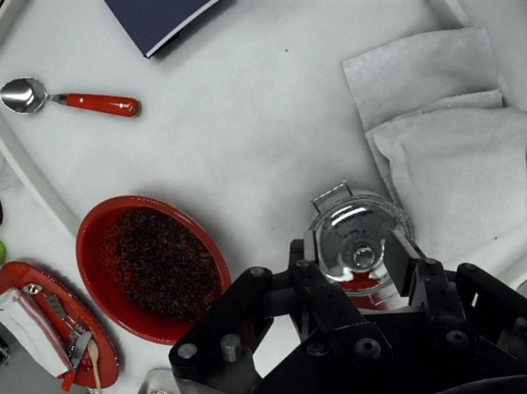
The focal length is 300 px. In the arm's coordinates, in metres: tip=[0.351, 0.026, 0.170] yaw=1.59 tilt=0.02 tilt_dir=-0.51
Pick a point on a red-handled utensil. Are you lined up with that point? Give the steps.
Red-handled utensil: at (14, 91)
Going straight down, the gripper lands at: (335, 203)
Gap right in the picture ≈ -0.346 m
Gap up in the picture ≈ 0.128 m
Picture right, in the arm's axes = (cos(yaw), sin(yaw)) = (cos(1.59), sin(1.59)) = (-0.019, 1.000)
Picture up, in the arm's axes = (-sin(yaw), cos(yaw)) = (-1.000, -0.019)
Move = gap right × picture right + gap up × picture up = -0.346 × (-0.019, 1.000) + 0.128 × (-1.000, -0.019) = (-0.121, -0.348) m
Target = tip + move = (0.351, 0.026) + (-0.121, -0.348) = (0.230, -0.322) m
Distance to move = √((-0.121)² + (-0.348)²) = 0.368 m
Lined up (within 0.02 m)? 0.368 ≥ 0.02, so no
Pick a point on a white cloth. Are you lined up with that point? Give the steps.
White cloth: at (450, 184)
Going straight down, the gripper lands at: (335, 203)
Gap right in the picture ≈ 0.108 m
Gap up in the picture ≈ 0.015 m
Picture right, in the arm's axes = (cos(yaw), sin(yaw)) = (cos(1.59), sin(1.59)) = (-0.019, 1.000)
Picture up, in the arm's axes = (-sin(yaw), cos(yaw)) = (-1.000, -0.019)
Move = gap right × picture right + gap up × picture up = 0.108 × (-0.019, 1.000) + 0.015 × (-1.000, -0.019) = (-0.017, 0.108) m
Target = tip + move = (0.351, 0.026) + (-0.017, 0.108) = (0.334, 0.134) m
Distance to move = √((-0.017)² + 0.108²) = 0.109 m
Lined up (within 0.02 m)? 0.109 ≥ 0.02, so no
